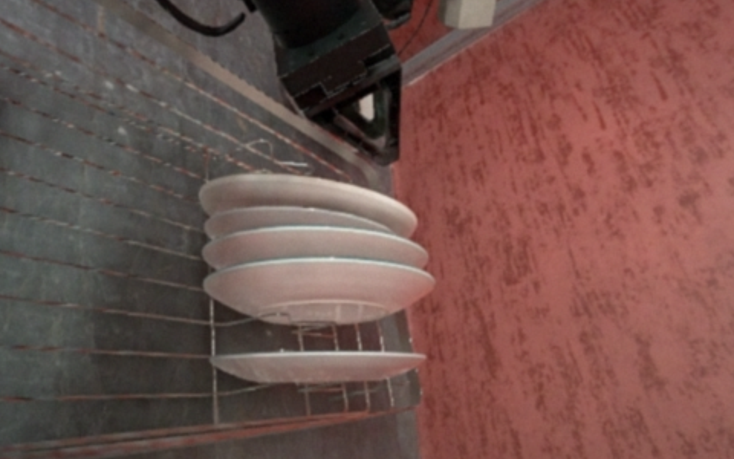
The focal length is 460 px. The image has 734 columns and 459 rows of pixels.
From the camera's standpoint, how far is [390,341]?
0.673 metres

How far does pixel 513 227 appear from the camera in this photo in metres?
0.709

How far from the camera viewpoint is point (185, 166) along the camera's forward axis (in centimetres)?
49.7

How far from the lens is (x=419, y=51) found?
1.030 meters

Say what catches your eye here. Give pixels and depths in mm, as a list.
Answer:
- white plate (372, 205): 367 mm

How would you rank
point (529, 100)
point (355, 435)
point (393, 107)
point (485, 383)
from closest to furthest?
1. point (393, 107)
2. point (355, 435)
3. point (485, 383)
4. point (529, 100)

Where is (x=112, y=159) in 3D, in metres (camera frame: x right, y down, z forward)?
(-0.225, -0.061, 0.432)

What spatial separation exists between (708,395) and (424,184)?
567 millimetres

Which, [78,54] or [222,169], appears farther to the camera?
[222,169]

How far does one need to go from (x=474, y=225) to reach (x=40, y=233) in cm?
58.6

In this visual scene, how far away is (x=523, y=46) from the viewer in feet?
2.879

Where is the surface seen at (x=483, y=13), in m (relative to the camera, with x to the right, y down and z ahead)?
(0.074, -0.133, 0.284)

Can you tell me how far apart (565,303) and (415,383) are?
10.26 inches

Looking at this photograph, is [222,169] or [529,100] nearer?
[222,169]

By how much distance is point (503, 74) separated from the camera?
0.878 meters

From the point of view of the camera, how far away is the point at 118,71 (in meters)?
0.479

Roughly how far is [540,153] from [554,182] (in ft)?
0.218

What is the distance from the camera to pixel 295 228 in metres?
0.329
